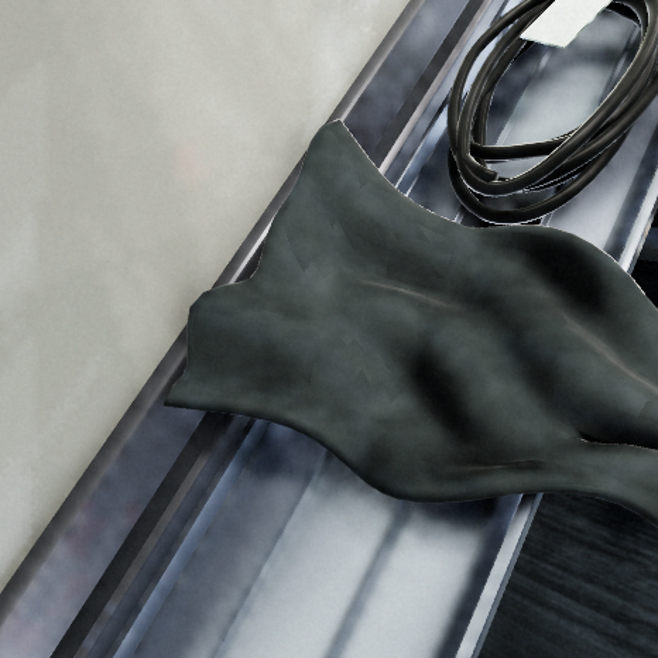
<question>Identify the one closer to the camera: the rag near <386, 338> or pixel <353, 129>. Format: JSON</question>
<answer>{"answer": "rag near <386, 338>"}</answer>
<question>How far back from the lens is pixel <295, 115> (millimetres)? Format: JSON</question>
<answer>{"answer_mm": 144}</answer>
<question>Measure the straight-line distance from pixel <479, 510> to the rag near <386, 338>. Use millimetres. Format: JSON</question>
<answer>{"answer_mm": 49}</answer>
